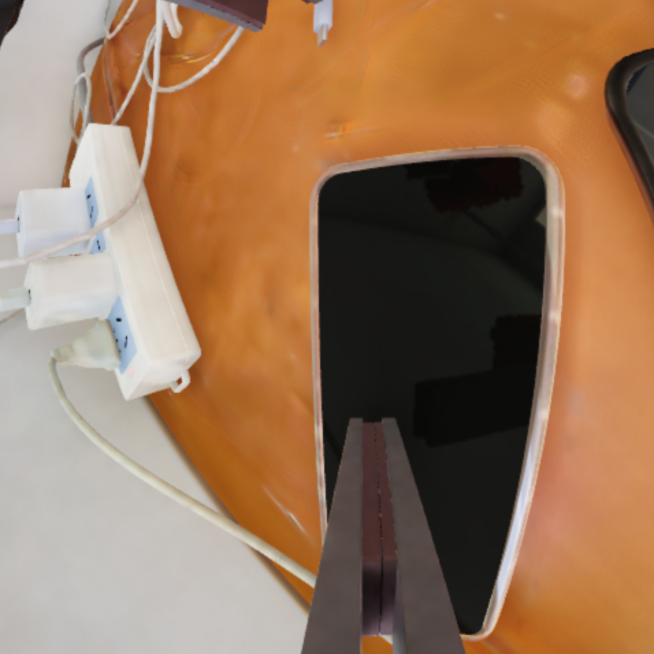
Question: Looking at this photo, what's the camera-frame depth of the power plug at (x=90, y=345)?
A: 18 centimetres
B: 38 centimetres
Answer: A

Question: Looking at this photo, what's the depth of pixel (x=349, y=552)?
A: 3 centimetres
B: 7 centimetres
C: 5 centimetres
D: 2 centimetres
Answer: C

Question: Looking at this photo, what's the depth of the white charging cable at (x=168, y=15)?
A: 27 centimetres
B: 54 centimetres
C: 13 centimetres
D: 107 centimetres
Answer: C

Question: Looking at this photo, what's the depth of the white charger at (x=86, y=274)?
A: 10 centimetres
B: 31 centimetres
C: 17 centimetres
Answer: C

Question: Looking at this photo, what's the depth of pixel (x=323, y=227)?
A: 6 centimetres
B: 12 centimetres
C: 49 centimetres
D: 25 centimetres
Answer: B

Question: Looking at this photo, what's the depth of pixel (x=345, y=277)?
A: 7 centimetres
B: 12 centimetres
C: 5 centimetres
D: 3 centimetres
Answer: B

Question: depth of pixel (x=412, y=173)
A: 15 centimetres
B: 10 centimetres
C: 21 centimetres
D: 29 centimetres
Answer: B

